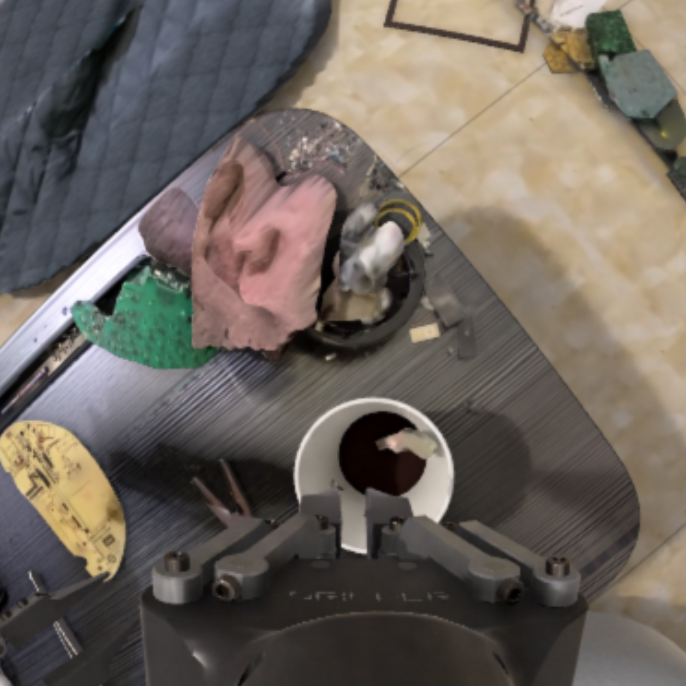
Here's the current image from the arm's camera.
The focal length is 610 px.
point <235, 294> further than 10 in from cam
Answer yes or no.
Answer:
Yes
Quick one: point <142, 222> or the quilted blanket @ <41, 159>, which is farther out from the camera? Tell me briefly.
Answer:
That's the quilted blanket @ <41, 159>.
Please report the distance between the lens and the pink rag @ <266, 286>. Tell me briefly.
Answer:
About 13.9 in from the camera.
